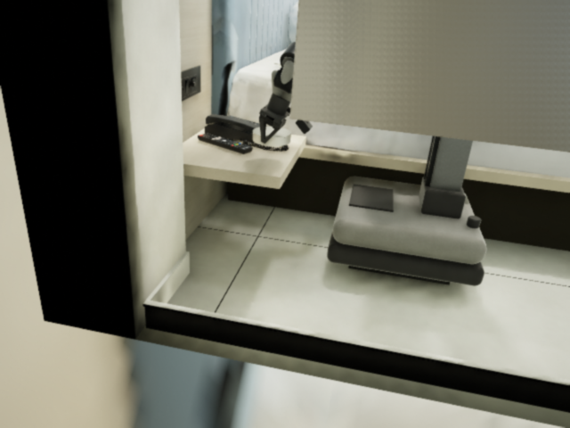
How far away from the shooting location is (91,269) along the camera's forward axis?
3.747 ft

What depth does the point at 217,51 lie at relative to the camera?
5.489 feet

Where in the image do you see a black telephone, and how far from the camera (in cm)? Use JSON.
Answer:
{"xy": [244, 123], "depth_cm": 158.4}

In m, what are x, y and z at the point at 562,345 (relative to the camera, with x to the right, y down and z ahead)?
(0.780, 0.369, 1.308)

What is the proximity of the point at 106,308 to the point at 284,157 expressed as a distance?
683 mm

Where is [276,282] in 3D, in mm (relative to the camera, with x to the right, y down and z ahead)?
(-27, 219, 1495)

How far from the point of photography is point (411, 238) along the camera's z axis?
143.1 centimetres

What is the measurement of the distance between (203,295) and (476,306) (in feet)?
2.779

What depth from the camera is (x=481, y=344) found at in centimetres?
128.7

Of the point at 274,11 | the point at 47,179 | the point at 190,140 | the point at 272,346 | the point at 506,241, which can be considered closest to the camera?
the point at 47,179

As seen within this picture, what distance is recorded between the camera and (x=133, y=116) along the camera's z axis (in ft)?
3.370

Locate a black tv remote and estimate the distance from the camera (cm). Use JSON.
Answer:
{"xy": [240, 150], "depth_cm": 146.5}

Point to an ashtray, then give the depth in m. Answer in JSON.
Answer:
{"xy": [279, 141], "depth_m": 1.345}

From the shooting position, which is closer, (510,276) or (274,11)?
(510,276)

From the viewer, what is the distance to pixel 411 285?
5.025 ft

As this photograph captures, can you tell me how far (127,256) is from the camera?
1103 mm

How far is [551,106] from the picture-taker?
836 mm

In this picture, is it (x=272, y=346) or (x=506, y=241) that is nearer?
(x=272, y=346)

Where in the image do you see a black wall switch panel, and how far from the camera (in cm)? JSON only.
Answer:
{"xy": [183, 73], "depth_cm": 144.9}

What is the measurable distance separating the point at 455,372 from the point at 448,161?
0.678 metres

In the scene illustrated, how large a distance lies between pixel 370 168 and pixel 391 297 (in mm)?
598
